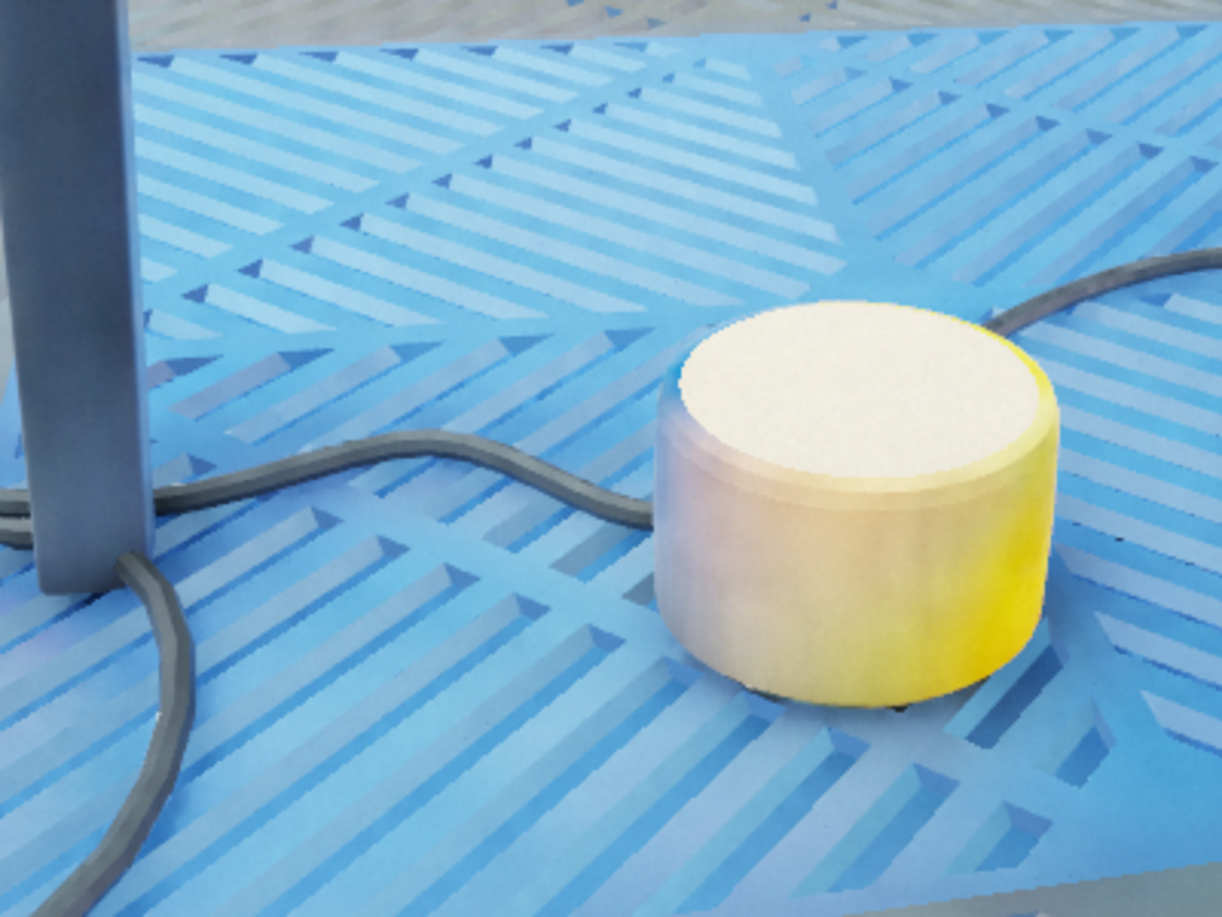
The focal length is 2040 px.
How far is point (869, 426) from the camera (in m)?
0.351
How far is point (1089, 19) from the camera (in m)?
0.707
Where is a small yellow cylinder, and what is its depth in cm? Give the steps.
Location: (875, 618)
Edge pixels: (653, 572), (1044, 593)
Size in pixels = √((1044 − 653)² + (593 − 572)²) = 392 px
Real size ≈ 7.0 cm
Distance from the camera = focal length × real size / size in pixels = 2040 × 7.0 / 392 = 36.4 cm
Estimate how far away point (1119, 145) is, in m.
0.602
